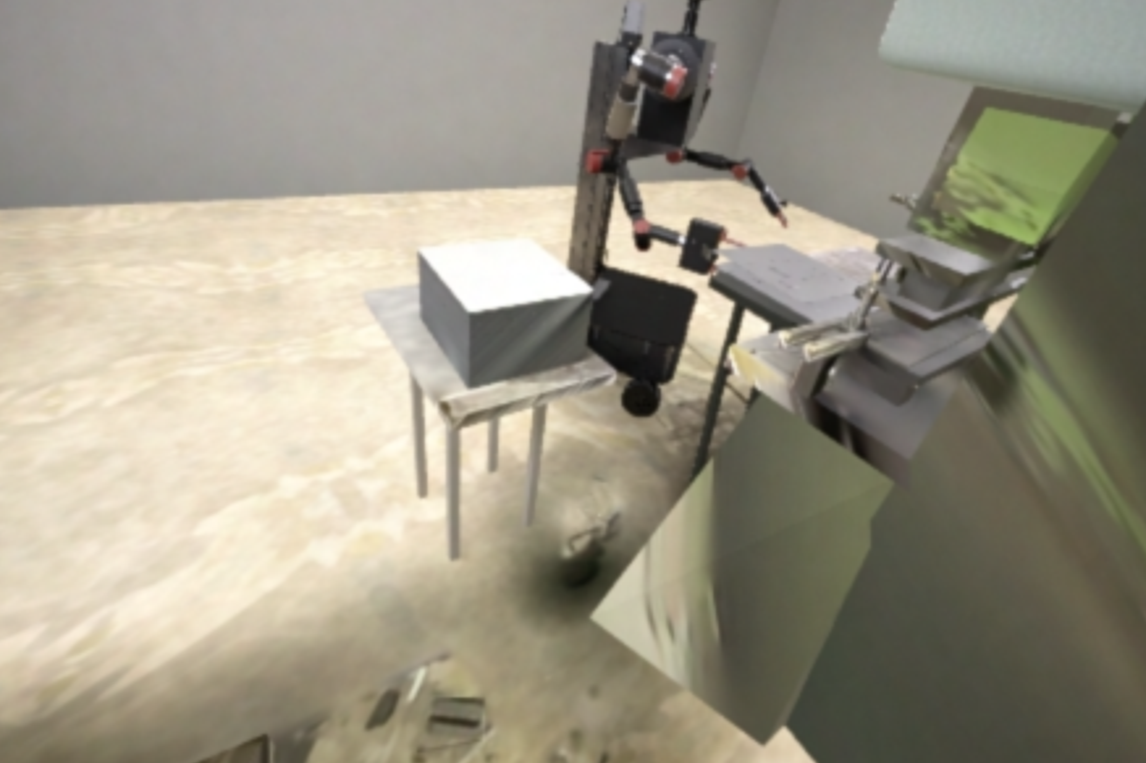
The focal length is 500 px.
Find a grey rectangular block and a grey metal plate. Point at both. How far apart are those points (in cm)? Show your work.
Grey rectangular block: at (499, 352), depth ≈ 95.9 cm
Grey metal plate: at (761, 260), depth ≈ 123.3 cm
Gap across the image ≈ 62.5 cm
Depth gap = 123.3 - 95.9 = 27.4 cm
Distance = √(gap across the image² + depth gap²) = √(62.5² + 27.4²) = 68.2 cm
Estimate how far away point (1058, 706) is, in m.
0.67
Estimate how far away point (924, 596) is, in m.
0.79
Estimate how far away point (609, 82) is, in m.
1.66
